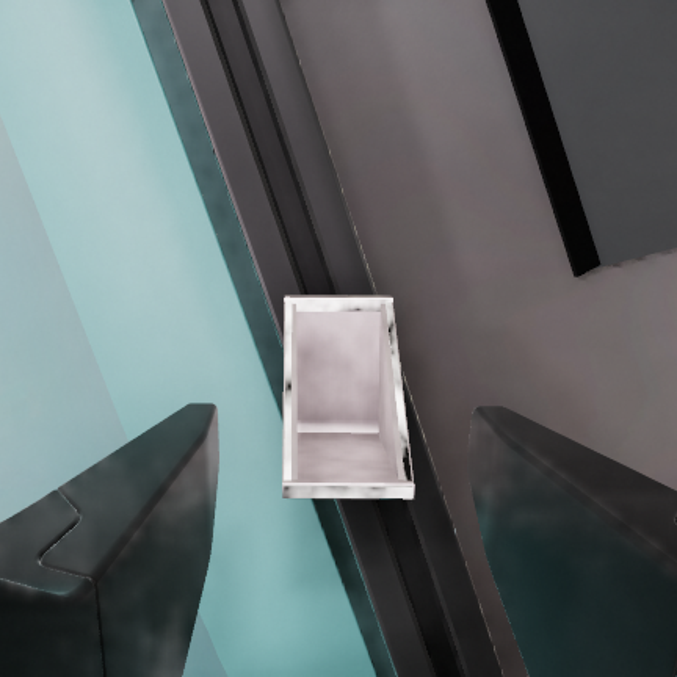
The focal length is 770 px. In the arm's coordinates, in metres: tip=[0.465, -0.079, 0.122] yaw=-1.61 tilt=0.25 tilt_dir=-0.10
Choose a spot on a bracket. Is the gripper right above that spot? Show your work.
Bracket: pixel (353, 448)
Where the gripper would land: (331, 406)
Offset right in the image ≈ 0.003 m
Offset up in the image ≈ -0.005 m
Image right, in the arm's axes = (cos(yaw), sin(yaw)) = (cos(-1.61), sin(-1.61)) = (-0.039, -0.999)
Image up, in the arm's axes = (-sin(yaw), cos(yaw)) = (0.999, -0.039)
Move = offset right · image right + offset up · image up = 0.003 · (-0.039, -0.999) + (-0.005) · (0.999, -0.039) = (-0.005, -0.003) m
New position = tip + move = (0.465, -0.079) + (-0.005, -0.003) = (0.460, -0.082) m
Length of the move = √((-0.005)² + (-0.003)²) = 0.006 m
Lined up (within 0.02 m)? 0.006 < 0.02, so yes
